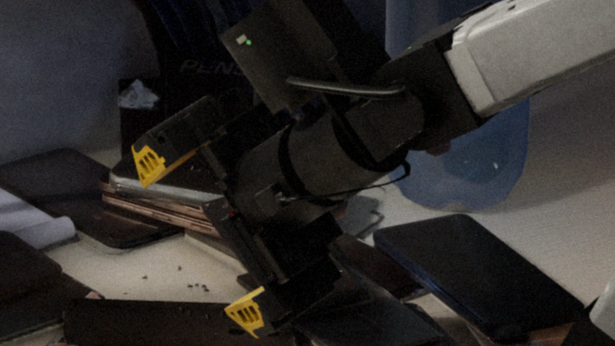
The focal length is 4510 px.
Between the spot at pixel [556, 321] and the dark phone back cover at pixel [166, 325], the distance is 26 cm.
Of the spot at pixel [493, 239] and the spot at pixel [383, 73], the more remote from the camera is the spot at pixel [493, 239].
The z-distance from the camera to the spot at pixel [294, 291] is 279 cm.
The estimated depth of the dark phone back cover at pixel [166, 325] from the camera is 296 cm.
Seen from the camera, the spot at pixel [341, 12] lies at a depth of 270 cm.
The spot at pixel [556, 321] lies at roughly 296 cm from the camera.
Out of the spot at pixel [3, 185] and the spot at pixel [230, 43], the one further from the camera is the spot at pixel [3, 185].
